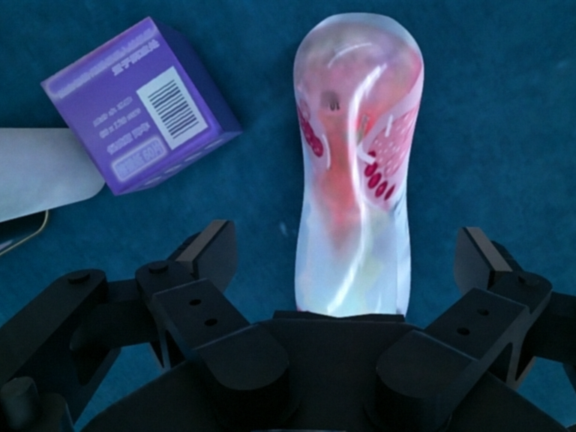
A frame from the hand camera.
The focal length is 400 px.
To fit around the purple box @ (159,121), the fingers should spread 7.9cm.
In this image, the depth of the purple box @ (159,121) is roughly 20.8cm.
